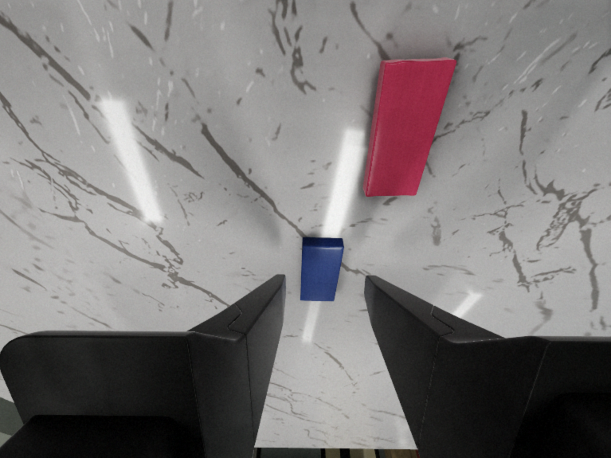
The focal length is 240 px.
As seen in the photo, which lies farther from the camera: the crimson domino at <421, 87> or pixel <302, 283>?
pixel <302, 283>
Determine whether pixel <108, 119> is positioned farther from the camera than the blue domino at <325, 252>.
no
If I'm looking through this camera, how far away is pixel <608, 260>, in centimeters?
12.5cm
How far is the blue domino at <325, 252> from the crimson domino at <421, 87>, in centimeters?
7.3cm
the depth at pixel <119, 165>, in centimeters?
9.3cm
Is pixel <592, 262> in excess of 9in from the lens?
no
